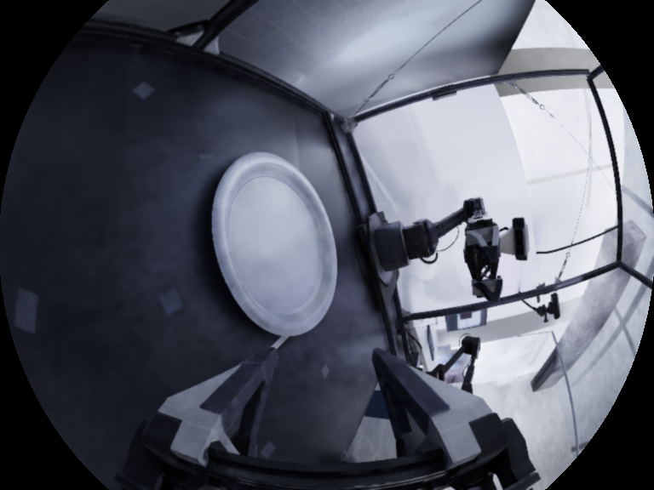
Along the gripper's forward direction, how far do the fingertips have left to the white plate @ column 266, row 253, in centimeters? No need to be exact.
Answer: 16 cm
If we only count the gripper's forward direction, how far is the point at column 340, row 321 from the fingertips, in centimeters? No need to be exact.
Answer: 25 cm
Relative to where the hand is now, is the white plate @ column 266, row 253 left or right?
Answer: Left
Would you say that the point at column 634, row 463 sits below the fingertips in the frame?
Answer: Yes
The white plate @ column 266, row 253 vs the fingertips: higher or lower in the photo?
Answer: Higher
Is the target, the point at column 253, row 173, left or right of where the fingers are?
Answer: Left
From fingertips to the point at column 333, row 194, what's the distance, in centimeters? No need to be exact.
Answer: 42 cm
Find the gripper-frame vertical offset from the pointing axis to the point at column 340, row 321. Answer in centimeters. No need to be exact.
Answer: 16 cm down
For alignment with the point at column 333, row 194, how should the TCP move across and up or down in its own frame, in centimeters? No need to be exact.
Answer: 2 cm right, then 7 cm up
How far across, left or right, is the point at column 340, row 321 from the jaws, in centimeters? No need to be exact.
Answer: 3 cm right
